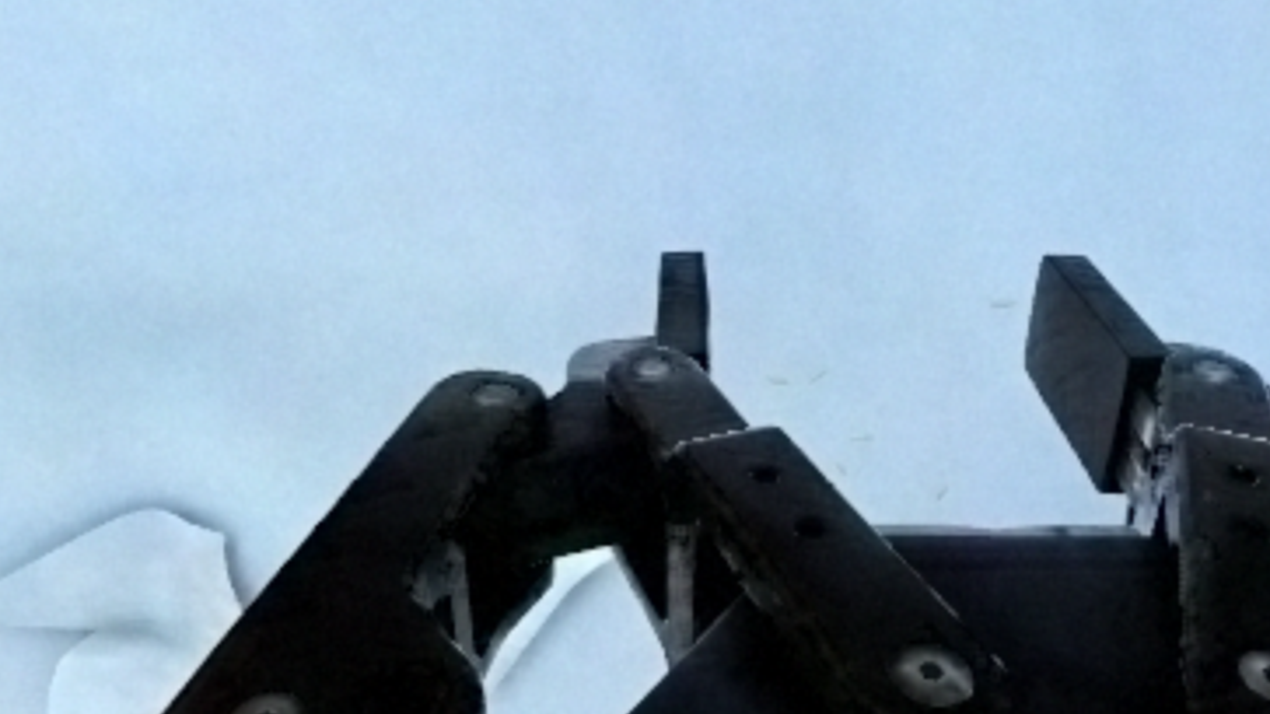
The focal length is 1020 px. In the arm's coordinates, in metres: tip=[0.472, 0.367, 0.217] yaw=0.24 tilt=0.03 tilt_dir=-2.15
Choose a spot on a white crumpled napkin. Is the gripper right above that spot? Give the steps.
White crumpled napkin: pixel (131, 568)
Spot straight below the gripper: (800, 95)
Offset right in the picture ≈ -0.216 m
Offset up in the picture ≈ -0.167 m
Picture right, in the arm's axes = (cos(yaw), sin(yaw)) = (cos(0.24), sin(0.24)) = (0.971, 0.238)
Picture up, in the arm's axes = (-sin(yaw), cos(yaw)) = (-0.238, 0.971)
Move = offset right · picture right + offset up · picture up = -0.216 · (0.971, 0.238) + (-0.167) · (-0.238, 0.971) = (-0.170, -0.214) m
Target = tip + move = (0.472, 0.367) + (-0.170, -0.214) = (0.302, 0.153) m
Length of the move = √((-0.170)² + (-0.214)²) = 0.273 m
Lined up (within 0.02 m)? 0.273 ≥ 0.02, so no
